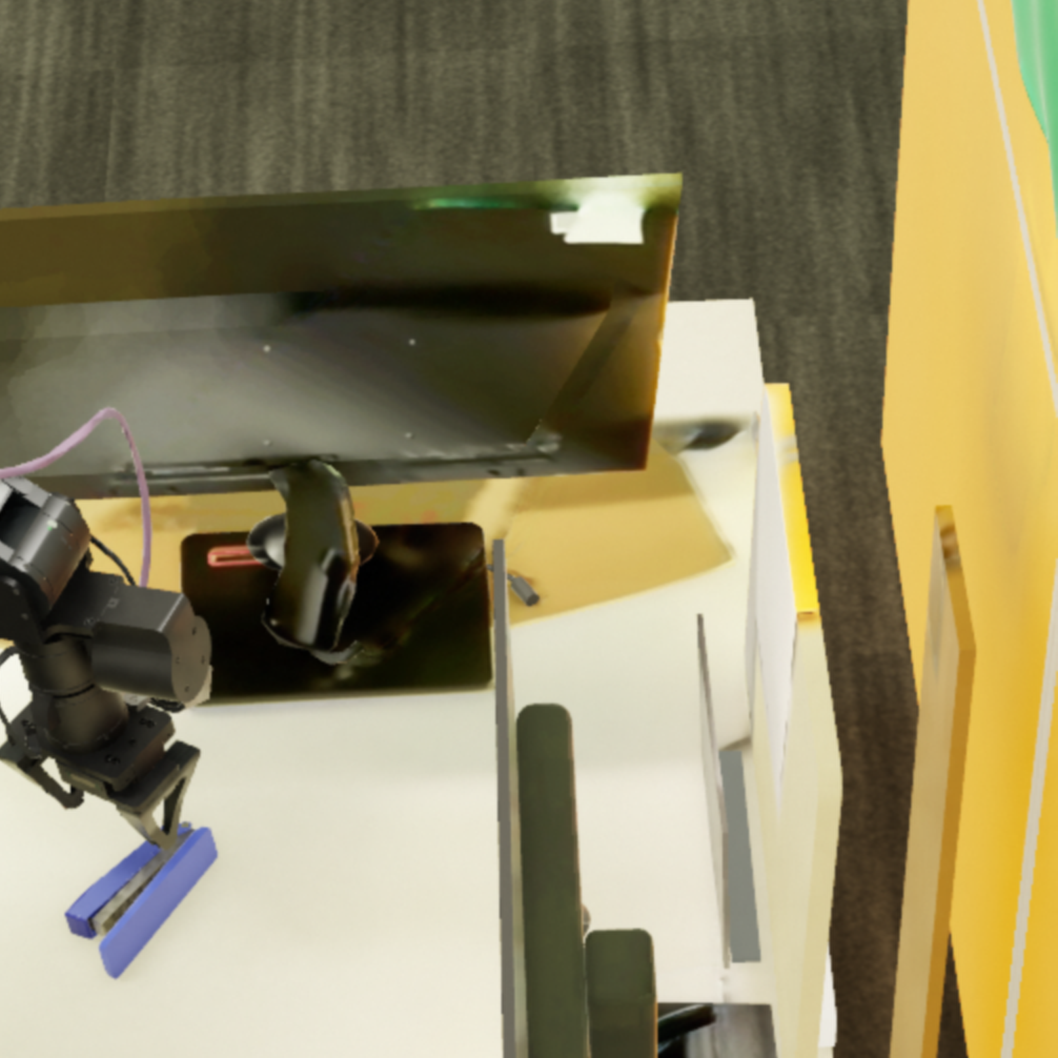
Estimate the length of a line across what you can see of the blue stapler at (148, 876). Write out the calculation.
True size ≈ 10.5 cm
Edge pixels: (99, 935), (192, 824)
Size in the image = sqrt((192 - 99)^2 + (935 - 824)^2) = 145 px
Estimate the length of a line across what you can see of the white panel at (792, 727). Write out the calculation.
True size ≈ 42.6 cm
Edge pixels: (760, 409), (824, 1046)
Size in the image = sqrt((824 - 760)^2 + (1046 - 409)^2) = 640 px
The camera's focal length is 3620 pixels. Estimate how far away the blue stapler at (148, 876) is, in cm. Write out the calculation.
Depth = focal length * true size / size in the image = 3620 * 10.5 / 145 = 262.1 cm
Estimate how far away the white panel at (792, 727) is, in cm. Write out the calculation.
Depth = focal length * true size / size in the image = 3620 * 42.6 / 640 = 241.0 cm
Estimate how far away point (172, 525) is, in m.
2.811
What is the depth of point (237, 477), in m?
2.655
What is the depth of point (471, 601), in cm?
270.4
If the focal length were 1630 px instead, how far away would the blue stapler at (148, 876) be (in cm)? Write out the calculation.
Depth = focal length * true size / size in the image = 1630 * 10.5 / 145 = 118.0 cm
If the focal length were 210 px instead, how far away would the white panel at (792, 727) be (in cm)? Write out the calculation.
Depth = focal length * true size / size in the image = 210 * 42.6 / 640 = 14.0 cm
